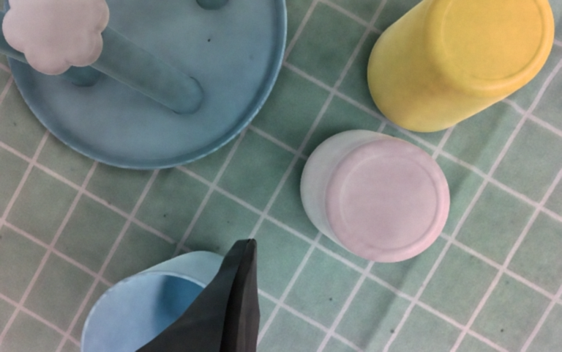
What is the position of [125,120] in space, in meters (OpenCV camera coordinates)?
(-0.104, -0.037, 0.251)

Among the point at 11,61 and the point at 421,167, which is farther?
the point at 11,61

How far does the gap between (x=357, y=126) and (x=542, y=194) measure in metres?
0.129

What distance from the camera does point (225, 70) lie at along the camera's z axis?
247mm

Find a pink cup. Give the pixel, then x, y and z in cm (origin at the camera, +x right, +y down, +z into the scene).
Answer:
(364, 182), at (3.7, 0.3, 16.8)

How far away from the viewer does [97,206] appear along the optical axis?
258 mm

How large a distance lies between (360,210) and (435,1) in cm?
9.7

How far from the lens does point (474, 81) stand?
16.3 centimetres

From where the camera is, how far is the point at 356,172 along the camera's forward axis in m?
0.168

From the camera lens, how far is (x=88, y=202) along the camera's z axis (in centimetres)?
25.8

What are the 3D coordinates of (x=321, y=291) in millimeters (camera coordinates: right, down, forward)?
(27, 78, 255)

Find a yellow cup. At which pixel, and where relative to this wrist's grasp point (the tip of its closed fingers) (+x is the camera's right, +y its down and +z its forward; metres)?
[448,79], offset (0.030, -0.066, 0.048)

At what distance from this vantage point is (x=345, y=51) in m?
0.246

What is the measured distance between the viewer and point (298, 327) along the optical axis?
0.256 m

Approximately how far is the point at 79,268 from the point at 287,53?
0.670ft

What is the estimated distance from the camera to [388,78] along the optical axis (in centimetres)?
21.1

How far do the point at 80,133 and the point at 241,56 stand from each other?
12.0 cm

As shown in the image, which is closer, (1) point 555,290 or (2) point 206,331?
(2) point 206,331
